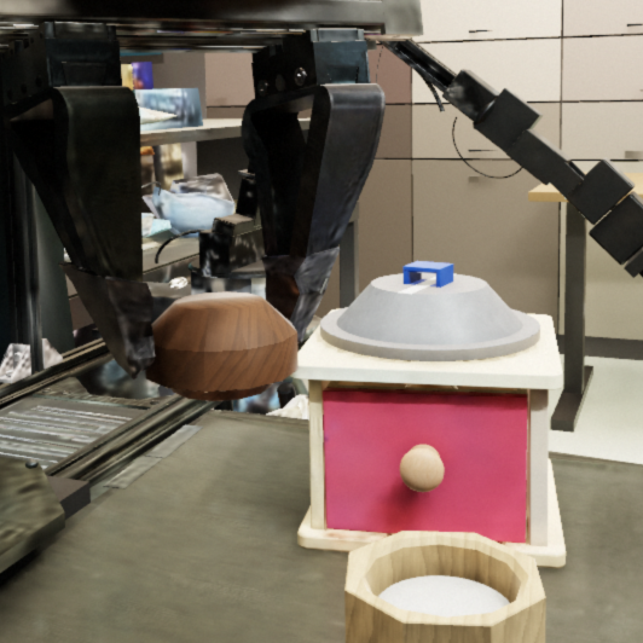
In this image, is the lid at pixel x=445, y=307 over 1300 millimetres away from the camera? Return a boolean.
false

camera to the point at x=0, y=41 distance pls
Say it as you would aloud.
two hundred fifty-six millimetres

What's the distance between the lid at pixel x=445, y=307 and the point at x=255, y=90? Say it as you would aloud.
two hundred ninety-nine millimetres

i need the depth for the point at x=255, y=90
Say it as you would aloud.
three hundred nine millimetres

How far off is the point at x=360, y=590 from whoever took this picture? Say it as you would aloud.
two hundred eighteen millimetres

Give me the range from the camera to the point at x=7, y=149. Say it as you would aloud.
eight hundred thirty-nine millimetres

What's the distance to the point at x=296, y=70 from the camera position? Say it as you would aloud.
two hundred eighty-four millimetres

